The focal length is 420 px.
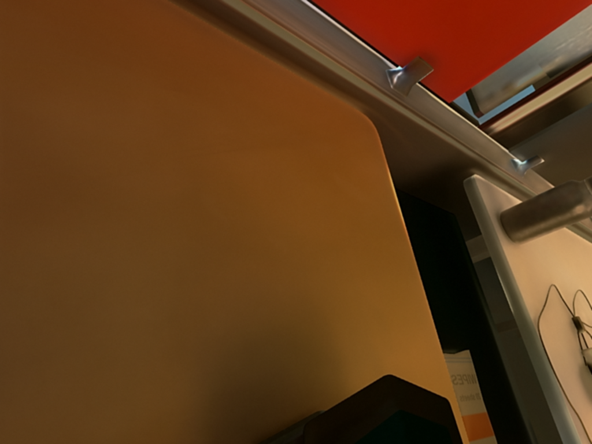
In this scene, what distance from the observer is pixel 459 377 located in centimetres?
77.7

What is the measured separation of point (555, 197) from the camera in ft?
2.72

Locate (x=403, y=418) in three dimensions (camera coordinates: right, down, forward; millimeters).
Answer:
(78, 143, 303)

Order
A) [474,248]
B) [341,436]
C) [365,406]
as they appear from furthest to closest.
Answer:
[474,248] > [365,406] > [341,436]

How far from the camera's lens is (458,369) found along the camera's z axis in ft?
2.58

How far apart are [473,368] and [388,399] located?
2.025 feet

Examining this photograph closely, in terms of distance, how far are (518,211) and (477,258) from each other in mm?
308

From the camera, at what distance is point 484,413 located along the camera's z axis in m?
0.78

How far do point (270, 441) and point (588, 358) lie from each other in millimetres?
837

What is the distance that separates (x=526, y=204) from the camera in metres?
0.87

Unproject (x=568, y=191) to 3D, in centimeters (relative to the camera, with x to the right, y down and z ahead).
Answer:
(53.2, -6.0, 81.4)

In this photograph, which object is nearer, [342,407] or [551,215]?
[342,407]

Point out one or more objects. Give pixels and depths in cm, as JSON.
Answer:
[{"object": "flask", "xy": [555, 210], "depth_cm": 82.6}]

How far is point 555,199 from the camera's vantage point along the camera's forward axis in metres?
0.83

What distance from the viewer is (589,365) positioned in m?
0.86

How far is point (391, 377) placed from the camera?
1.052 feet

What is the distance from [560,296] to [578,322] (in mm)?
64

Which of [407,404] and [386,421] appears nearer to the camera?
[386,421]
